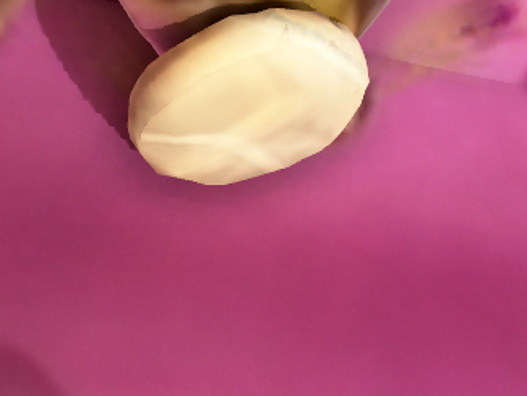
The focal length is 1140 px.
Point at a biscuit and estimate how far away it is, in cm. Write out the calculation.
Pixel: (229, 73)
Edge pixels: (139, 151), (358, 42)
Span in the image = √((358 - 139)² + (151 - 42)²) = 245 px
Actual span ≈ 4.2 cm
Depth = focal length · actual span / span in the image = 1140 · 4.2 / 245 = 19.5 cm
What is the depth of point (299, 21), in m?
0.18
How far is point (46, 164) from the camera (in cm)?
20.5
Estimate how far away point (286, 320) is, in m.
0.21
